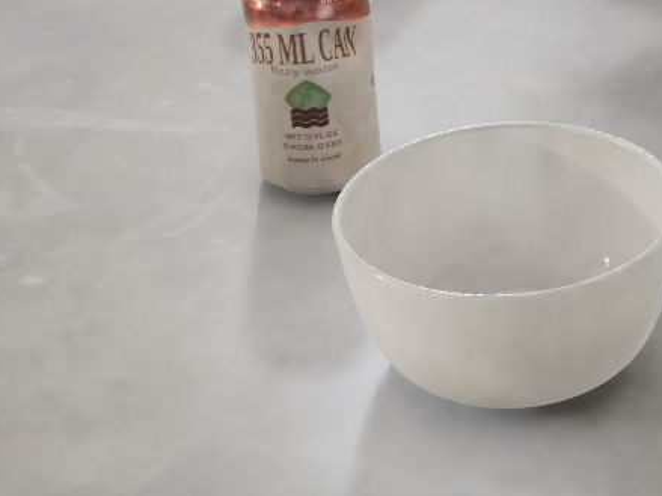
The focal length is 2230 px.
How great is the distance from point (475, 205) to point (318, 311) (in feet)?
0.299

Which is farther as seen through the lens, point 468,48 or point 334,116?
point 468,48

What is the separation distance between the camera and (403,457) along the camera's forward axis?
0.970m

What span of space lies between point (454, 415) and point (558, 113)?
0.935 feet

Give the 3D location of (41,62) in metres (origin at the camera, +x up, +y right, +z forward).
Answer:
(0.112, -0.175, 1.345)

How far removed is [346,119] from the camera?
114.7 centimetres

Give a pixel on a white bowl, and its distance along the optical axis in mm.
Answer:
[569,243], 1062 mm

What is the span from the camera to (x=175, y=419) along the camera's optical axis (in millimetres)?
1011

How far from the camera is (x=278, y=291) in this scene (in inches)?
43.15

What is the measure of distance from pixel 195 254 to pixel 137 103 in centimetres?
18.0

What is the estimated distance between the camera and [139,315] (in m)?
1.089

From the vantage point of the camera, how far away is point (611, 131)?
3.944 ft

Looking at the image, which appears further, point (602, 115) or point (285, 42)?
point (602, 115)

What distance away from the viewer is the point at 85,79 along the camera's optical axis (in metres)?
1.320

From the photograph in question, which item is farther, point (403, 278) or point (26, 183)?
point (26, 183)

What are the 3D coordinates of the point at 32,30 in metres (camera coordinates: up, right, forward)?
(0.135, -0.185, 1.385)

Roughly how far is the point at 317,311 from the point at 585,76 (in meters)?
0.270

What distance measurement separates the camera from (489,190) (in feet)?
3.492
